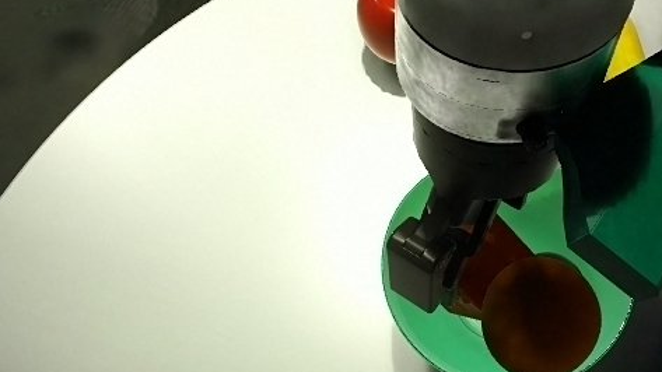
Depth to the orange fruit at (542, 343), please. Answer in cm. Tell me briefly. Roughly 41.5cm.
So how far away from us is the surface at (3, 353) in this picture? Answer in cm. Tell me briefly. About 57.3cm from the camera.
From the camera's point of view, is the surface at (23, 118) more than 300cm away? Write 1 for yes and 0 for no. 0
Where along the depth axis is the surface at (136, 21), counting from the camera? Answer in cm. Tell me briefly. Roughly 160.8cm from the viewpoint.
When you look at this picture and think about how far things are from the camera, which would you say is nearer, the surface at (519, 9) or the surface at (58, 267)? Tell me briefly. The surface at (519, 9) is nearer.
Guess how far the surface at (535, 81) is from the lens. Answer in cm. Tell me briefly. I'd estimate 26.9cm.
Tell me how far into the scene the surface at (291, 42) sits, measured from the camera. Answer in cm. Tell me briefly. Approximately 64.6cm.
Compute the norm of the vector from the surface at (23, 118) to the surface at (58, 267). Answer in cm. Tell me briefly. Just about 105.5cm.
